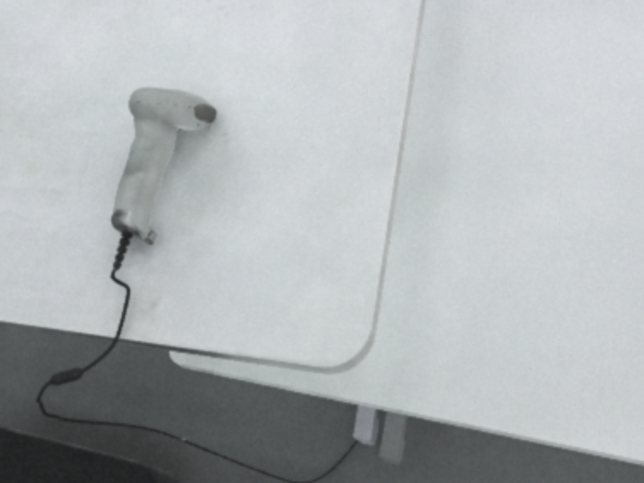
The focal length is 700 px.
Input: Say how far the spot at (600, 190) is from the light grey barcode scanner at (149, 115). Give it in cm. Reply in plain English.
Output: The direct distance between the spot at (600, 190) and the light grey barcode scanner at (149, 115) works out to 40.9 cm.
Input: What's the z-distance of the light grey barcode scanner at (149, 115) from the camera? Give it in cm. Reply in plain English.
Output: In this image, the depth of the light grey barcode scanner at (149, 115) is roughly 63.4 cm.
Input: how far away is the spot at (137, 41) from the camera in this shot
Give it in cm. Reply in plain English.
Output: The photo places the spot at (137, 41) at a depth of 78.1 cm.
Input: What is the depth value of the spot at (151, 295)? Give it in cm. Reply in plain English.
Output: The distance from the camera to the spot at (151, 295) is 64.6 cm.
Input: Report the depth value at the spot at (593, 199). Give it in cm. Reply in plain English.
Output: Along the camera's viewing axis, the spot at (593, 199) is 63.9 cm out.
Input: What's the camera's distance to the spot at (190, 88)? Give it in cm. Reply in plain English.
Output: The z-distance from the camera to the spot at (190, 88) is 73.6 cm.
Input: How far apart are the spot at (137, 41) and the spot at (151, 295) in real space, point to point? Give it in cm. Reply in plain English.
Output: The real-world distance between the spot at (137, 41) and the spot at (151, 295) is approximately 31.6 cm.
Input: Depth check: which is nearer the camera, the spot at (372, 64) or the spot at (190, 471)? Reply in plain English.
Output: Between the spot at (372, 64) and the spot at (190, 471), the one that comes first in depth is the spot at (372, 64).
